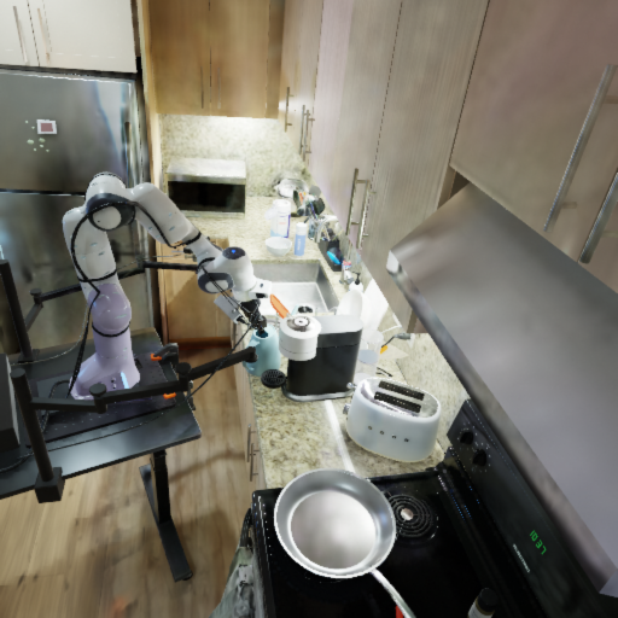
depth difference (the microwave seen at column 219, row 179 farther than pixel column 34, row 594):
0.9 m
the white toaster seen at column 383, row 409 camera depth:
1.6 m
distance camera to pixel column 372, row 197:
1.4 m
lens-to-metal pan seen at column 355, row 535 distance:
1.3 m
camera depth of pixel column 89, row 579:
2.1 m
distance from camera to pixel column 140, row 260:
2.1 m
